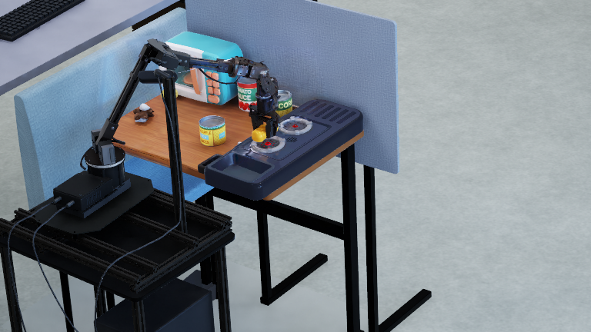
1. So how far away from us is the dark toy stove located at (278, 154) in this picture? Answer in m. Answer in a sentence.
It's 4.46 meters away.
2. So how far away from us is the spot at (281, 104) in this picture? Answer in m. Answer in a sentence.
It's 4.69 meters away.
3. So how far away from us is the spot at (19, 247) in this picture? Answer in m. Answer in a sentence.
It's 4.30 meters away.
4. So how far away from us is the spot at (313, 84) in this picture? Answer in m. Answer in a sentence.
It's 4.72 meters away.
5. So how far away from us is the spot at (65, 128) in this picture? Answer in m. Answer in a sentence.
It's 4.75 meters away.
6. So how far away from us is the spot at (25, 1) in this picture? Answer in m. Answer in a sentence.
It's 5.41 meters away.
